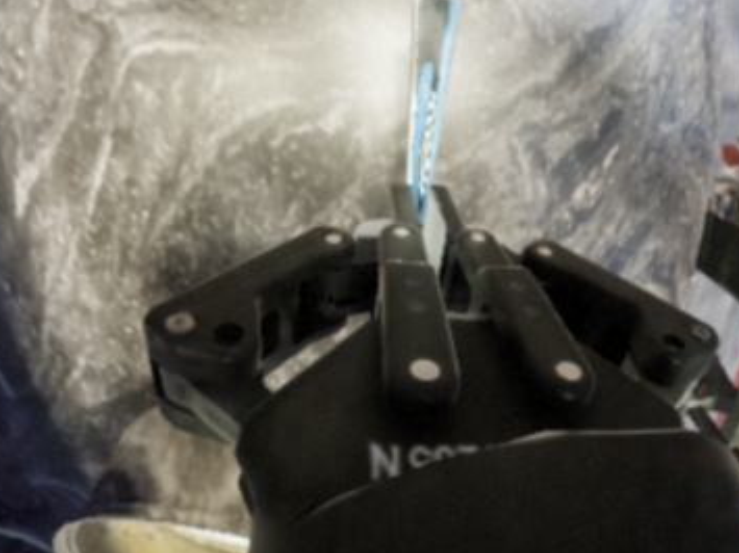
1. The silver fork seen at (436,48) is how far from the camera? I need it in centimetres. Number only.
14.3
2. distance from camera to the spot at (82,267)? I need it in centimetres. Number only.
21.5
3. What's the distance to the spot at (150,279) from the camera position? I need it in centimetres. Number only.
22.0
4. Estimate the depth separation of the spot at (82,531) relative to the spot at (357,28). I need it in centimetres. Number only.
3.5
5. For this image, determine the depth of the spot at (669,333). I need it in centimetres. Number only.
9.5
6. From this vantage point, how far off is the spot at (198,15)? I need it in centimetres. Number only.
16.3
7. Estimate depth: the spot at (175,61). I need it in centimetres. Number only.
17.1
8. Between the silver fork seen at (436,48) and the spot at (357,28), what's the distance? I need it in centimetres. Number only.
4.4
